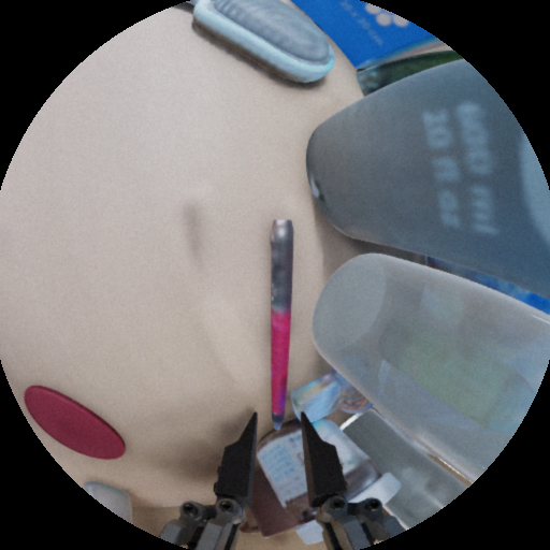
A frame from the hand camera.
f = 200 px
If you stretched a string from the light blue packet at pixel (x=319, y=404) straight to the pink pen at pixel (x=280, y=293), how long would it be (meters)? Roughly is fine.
Straight line: 0.10 m.
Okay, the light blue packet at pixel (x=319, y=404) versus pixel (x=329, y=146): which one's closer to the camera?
The closer one is pixel (x=329, y=146).
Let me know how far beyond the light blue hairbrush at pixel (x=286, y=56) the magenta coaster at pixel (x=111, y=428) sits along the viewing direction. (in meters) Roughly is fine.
The gap is 0.02 m.
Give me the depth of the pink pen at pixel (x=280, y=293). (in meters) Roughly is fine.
Around 0.09 m.
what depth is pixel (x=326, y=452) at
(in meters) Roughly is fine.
0.06 m from the camera.
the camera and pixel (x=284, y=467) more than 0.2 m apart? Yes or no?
No
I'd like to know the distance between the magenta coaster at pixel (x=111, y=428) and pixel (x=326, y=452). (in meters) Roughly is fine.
The distance is about 0.14 m.
